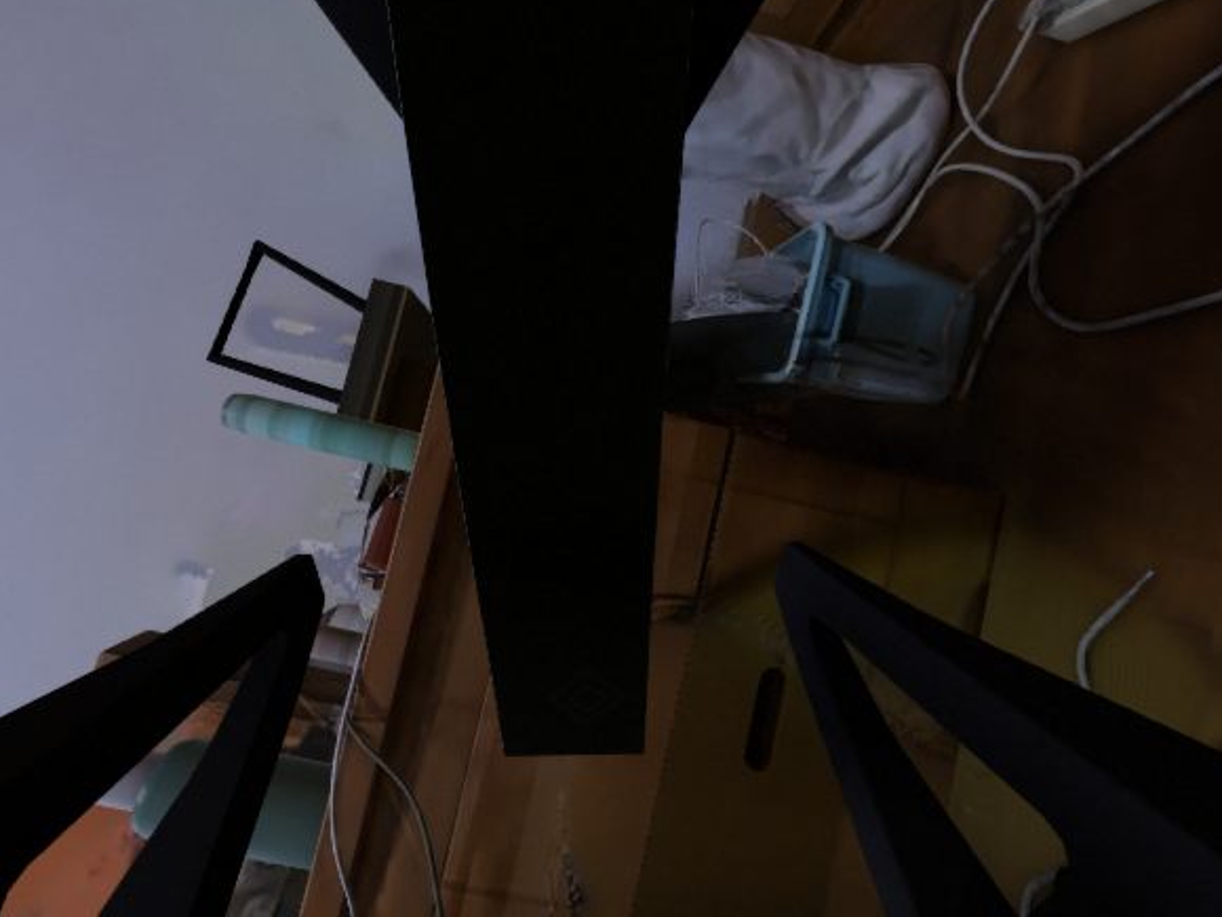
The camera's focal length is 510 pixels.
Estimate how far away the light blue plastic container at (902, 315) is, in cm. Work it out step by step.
True size ≈ 13.7 cm
Edges: (812, 385), (834, 236)
Apparent size = √((834 - 812)² + (385 - 236)²) = 151 px
Distance from the camera = focal length × true size / apparent size = 510 × 13.7 / 151 = 46.3 cm
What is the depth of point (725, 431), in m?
0.397
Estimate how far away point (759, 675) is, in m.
0.390
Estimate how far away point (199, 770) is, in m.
0.082
